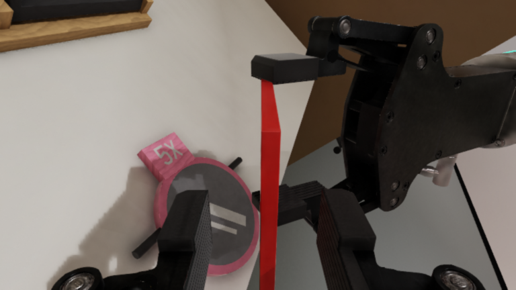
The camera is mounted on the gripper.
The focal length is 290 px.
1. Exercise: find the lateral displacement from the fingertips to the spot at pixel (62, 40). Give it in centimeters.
14.7 centimeters to the left
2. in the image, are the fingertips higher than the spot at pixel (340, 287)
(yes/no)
yes
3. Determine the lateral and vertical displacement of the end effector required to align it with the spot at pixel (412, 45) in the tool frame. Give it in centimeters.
6.0 centimeters to the right / 4.0 centimeters up
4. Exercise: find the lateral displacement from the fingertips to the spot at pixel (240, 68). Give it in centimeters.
2.4 centimeters to the left
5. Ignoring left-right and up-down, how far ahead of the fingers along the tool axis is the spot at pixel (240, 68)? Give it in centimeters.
32.4 centimeters
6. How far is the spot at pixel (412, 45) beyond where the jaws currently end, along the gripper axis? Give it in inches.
2.4 inches
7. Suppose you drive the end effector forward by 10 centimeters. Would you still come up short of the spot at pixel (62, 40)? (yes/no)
yes
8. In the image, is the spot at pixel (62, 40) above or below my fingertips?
above
